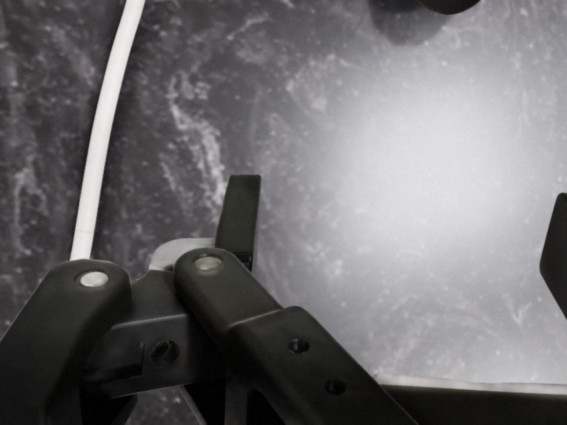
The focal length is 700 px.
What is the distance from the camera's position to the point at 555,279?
0.521ft

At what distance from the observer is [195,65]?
340mm

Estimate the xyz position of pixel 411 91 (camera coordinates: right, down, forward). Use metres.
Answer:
(0.064, -0.060, 0.348)

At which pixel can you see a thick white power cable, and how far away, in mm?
(100, 129), 320 mm

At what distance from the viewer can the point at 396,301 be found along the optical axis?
33.9 cm

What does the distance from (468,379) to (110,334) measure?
0.862ft

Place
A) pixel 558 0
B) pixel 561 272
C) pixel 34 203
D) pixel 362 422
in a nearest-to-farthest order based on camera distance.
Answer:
pixel 362 422
pixel 561 272
pixel 34 203
pixel 558 0

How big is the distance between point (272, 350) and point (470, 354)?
0.880 ft

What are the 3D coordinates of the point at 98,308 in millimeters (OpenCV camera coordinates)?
(-28, 15, 106)

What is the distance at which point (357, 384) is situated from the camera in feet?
0.288

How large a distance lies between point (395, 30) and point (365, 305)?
0.451 ft

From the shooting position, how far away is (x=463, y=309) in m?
0.341

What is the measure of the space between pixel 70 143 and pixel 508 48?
0.223 m

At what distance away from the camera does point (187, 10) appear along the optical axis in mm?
342

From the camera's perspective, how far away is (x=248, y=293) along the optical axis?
0.365ft

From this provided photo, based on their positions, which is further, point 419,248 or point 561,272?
point 419,248

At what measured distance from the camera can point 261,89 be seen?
0.342 m
